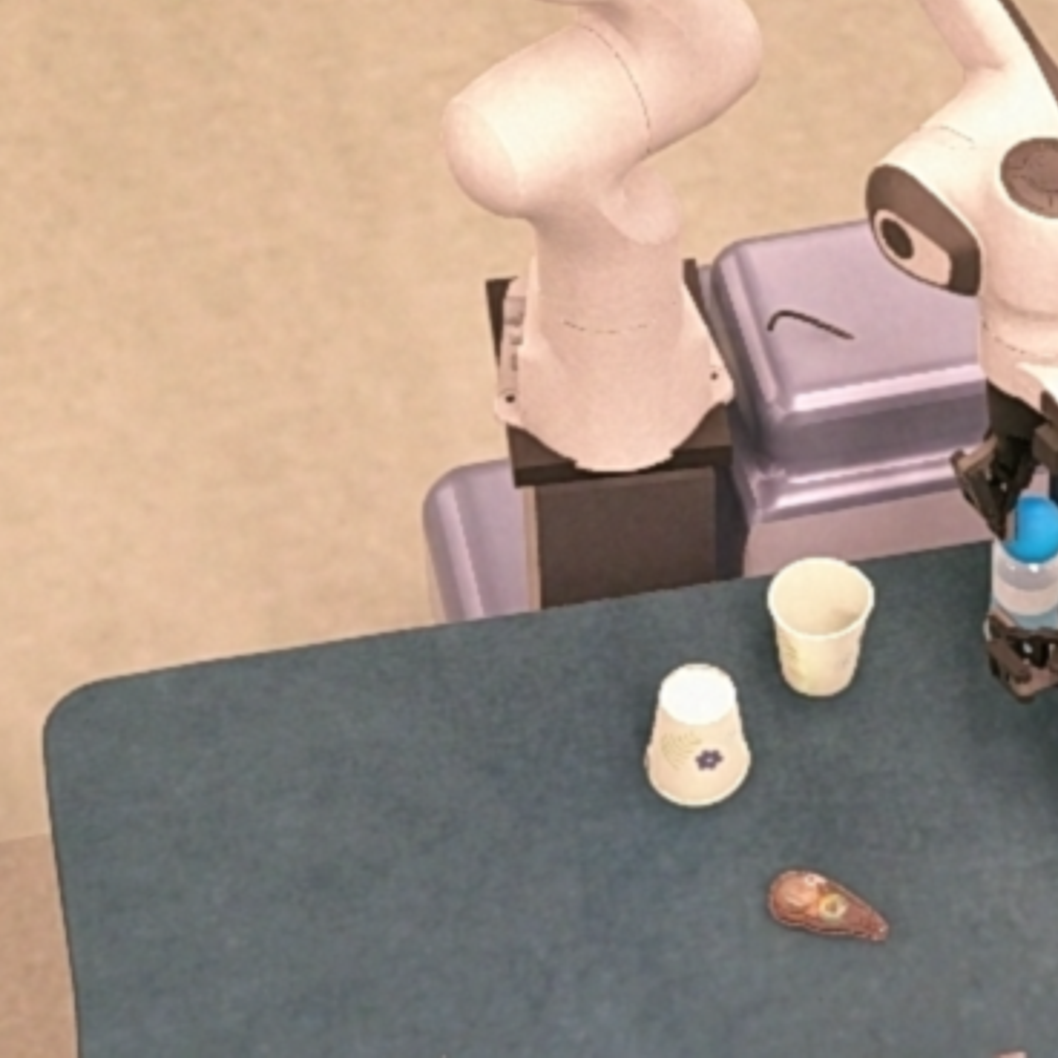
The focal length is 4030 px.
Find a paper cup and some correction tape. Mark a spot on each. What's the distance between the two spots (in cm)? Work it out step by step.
Paper cup: pixel (702, 731), depth: about 286.3 cm
Correction tape: pixel (823, 904), depth: about 283.3 cm
Offset in the image plane: about 14.6 cm
Depth offset = 286.3 - 283.3 = 3.0 cm
Total distance = sqrt(offset in the image plane^2 + depth offset^2) = sqrt(14.6^2 + 3.0^2) = 14.9 cm
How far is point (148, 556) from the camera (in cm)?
404.7
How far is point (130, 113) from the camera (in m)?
4.481
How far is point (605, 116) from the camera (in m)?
2.847
